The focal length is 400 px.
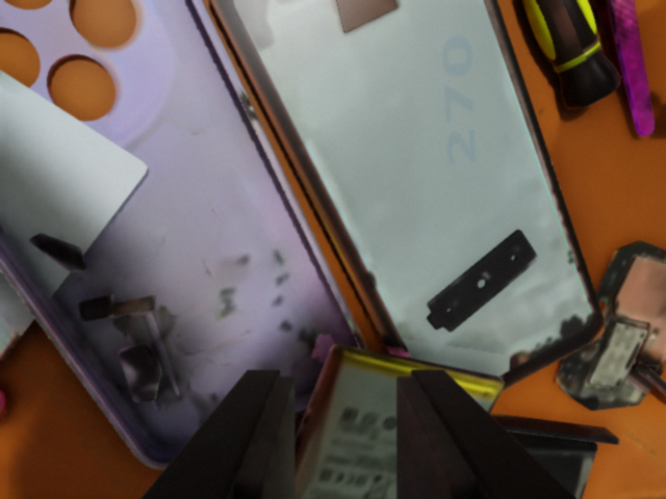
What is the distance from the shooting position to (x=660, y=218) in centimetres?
16.3

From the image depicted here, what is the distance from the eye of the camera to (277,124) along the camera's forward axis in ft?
0.41

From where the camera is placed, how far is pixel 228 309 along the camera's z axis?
140mm

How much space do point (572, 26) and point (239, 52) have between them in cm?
10.4

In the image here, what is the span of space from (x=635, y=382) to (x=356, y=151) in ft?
0.53

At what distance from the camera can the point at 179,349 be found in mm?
140

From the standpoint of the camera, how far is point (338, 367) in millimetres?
130

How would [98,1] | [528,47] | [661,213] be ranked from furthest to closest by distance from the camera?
[661,213]
[528,47]
[98,1]

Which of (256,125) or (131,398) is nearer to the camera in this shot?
(256,125)

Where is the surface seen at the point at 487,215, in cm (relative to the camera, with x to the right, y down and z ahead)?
(5.5, -1.2, 14.2)

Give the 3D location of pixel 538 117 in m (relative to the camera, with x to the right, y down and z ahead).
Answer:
(0.074, -0.047, 0.145)

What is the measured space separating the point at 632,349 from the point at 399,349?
10.4 cm

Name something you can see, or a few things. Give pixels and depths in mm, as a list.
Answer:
- small black bracket [489,267]: 145 mm
- white packaging card [53,150]: 119 mm
- curved tweezers [630,52]: 141 mm

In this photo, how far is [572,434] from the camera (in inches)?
6.69

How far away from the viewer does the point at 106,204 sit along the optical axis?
0.12 metres

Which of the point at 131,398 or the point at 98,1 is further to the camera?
the point at 131,398

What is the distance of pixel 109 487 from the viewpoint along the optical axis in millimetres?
150

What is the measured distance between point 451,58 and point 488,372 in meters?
0.12
